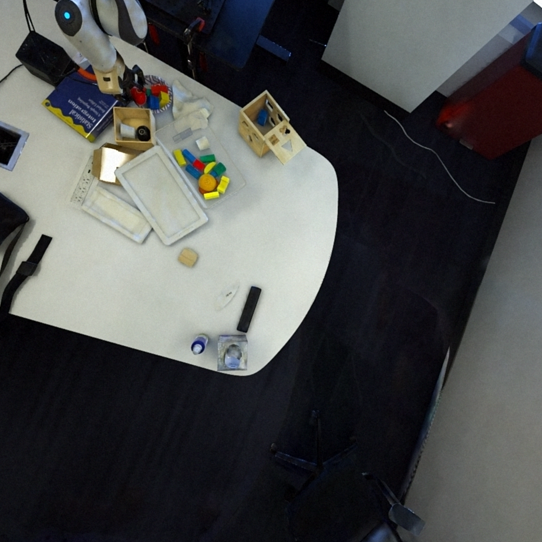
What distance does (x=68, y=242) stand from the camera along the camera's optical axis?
1.00m

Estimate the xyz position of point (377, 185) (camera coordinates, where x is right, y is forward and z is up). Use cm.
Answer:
(87.2, 203.8, 69.5)

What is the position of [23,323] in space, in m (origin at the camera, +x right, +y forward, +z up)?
(-1.572, 1.617, -0.336)

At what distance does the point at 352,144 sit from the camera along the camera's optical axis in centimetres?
201.5

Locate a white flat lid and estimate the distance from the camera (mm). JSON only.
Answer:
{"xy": [150, 174], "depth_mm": 998}

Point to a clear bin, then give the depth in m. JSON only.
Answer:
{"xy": [177, 130], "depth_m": 0.998}

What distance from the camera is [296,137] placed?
3.345 ft

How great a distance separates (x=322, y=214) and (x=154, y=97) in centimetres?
82.2

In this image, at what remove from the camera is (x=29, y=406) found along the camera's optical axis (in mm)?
1604

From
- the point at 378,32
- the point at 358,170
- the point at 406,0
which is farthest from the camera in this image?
the point at 358,170

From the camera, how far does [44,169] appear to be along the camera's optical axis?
0.99 metres

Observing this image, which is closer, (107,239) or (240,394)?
(107,239)

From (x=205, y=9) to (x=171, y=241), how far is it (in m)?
0.84

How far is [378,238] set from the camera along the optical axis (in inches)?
79.74

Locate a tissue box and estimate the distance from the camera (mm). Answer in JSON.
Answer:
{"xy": [236, 344], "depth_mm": 955}

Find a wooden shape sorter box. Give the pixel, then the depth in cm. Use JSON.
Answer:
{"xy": [261, 145], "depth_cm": 103.2}

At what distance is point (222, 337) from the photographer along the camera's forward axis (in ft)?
3.37

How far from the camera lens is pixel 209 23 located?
3.112 ft

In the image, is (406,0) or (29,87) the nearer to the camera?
(29,87)

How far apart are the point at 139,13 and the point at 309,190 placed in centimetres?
77.1

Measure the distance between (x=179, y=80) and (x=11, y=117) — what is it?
63.9cm
